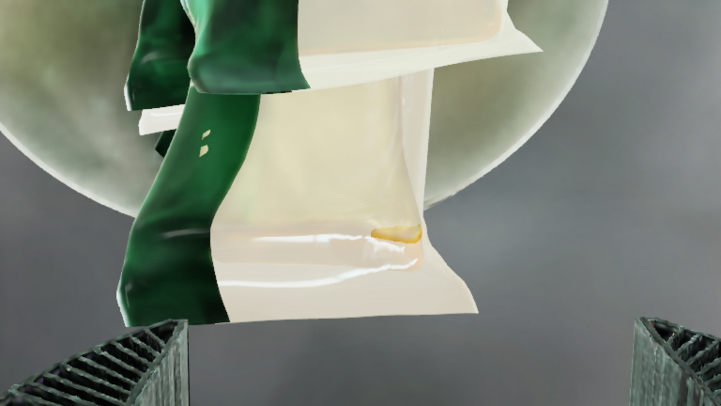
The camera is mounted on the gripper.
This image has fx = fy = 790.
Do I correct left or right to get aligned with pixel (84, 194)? left
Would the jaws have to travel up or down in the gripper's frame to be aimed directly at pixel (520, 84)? up
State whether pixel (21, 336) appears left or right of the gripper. left
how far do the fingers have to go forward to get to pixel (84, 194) 11.1 centimetres
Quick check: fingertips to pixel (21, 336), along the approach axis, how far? 20.8 centimetres
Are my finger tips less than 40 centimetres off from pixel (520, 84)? yes
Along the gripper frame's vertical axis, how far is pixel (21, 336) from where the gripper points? 9.1 centimetres down
